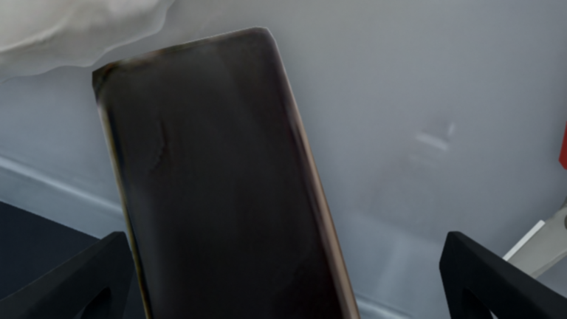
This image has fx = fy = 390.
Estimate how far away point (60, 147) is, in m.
0.158
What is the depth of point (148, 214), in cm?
14.1
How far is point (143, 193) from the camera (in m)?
0.141
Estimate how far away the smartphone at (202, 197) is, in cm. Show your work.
True size ≈ 7.2 cm
Edges: (123, 216), (317, 170)
Apparent size = sqrt((317 - 123)^2 + (216 - 170)^2) = 199 px
Distance from the camera = focal length * true size / apparent size = 390 * 7.2 / 199 = 14.1 cm
